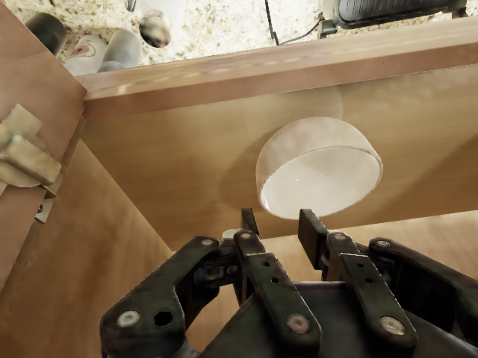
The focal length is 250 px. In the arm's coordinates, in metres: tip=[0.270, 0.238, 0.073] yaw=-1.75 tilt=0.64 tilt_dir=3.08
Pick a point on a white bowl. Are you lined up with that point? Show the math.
White bowl: at (327, 154)
Where the gripper would land if lowered straight down: (254, 122)
Gap right in the image ≈ 0.079 m
Gap up in the image ≈ -0.039 m
Image right, in the arm's axes = (cos(yaw), sin(yaw)) = (cos(-1.75), sin(-1.75)) = (-0.178, -0.984)
Image up, in the arm's axes = (-sin(yaw), cos(yaw)) = (0.984, -0.178)
Move = gap right × image right + gap up × image up = 0.079 × (-0.178, -0.984) + (-0.039) × (0.984, -0.178) = (-0.052, -0.071) m
New position = tip + move = (0.270, 0.238) + (-0.052, -0.071) = (0.218, 0.167) m
Distance to move = √((-0.052)² + (-0.071)²) = 0.088 m
Lined up (within 0.02 m)? 0.088 ≥ 0.02, so no
